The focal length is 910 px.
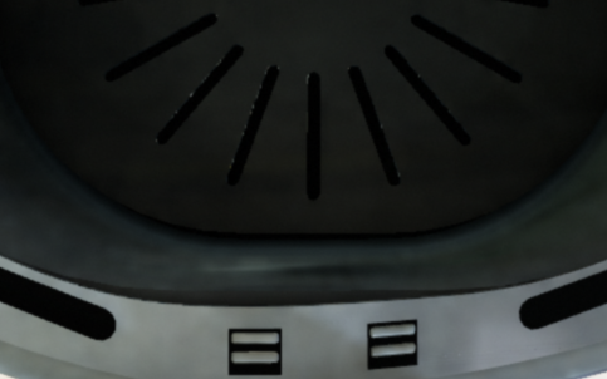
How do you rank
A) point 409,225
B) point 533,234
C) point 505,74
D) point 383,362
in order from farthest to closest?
point 505,74 → point 409,225 → point 533,234 → point 383,362

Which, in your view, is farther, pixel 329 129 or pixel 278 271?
pixel 329 129

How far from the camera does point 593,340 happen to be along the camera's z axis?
0.16 meters

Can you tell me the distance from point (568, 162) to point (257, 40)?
0.11m

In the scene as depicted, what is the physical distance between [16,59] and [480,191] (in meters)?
0.15

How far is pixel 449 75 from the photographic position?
0.919 ft

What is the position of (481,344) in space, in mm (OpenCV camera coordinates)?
(31, 27, 156)

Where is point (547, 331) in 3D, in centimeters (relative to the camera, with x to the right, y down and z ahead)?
(4.2, 2.5, 15.6)

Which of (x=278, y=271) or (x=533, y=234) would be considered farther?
(x=533, y=234)

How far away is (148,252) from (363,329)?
0.10 meters

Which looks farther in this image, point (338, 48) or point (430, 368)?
point (338, 48)

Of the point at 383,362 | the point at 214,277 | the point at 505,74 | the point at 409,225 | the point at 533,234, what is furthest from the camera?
the point at 505,74

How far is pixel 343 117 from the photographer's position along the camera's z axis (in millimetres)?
280

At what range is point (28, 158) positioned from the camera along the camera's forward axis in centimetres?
26.8

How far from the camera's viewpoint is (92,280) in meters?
0.16

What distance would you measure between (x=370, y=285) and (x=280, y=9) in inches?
5.32

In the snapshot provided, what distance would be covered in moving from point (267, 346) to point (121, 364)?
0.03 m

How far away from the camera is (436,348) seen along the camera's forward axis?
6.13 inches

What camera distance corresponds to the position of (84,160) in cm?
28.1

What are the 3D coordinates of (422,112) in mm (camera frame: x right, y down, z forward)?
(37, -24, 280)

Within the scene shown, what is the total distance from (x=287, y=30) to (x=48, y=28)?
0.07 m

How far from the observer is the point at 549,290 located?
15.7cm

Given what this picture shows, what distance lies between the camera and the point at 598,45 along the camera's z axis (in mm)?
280
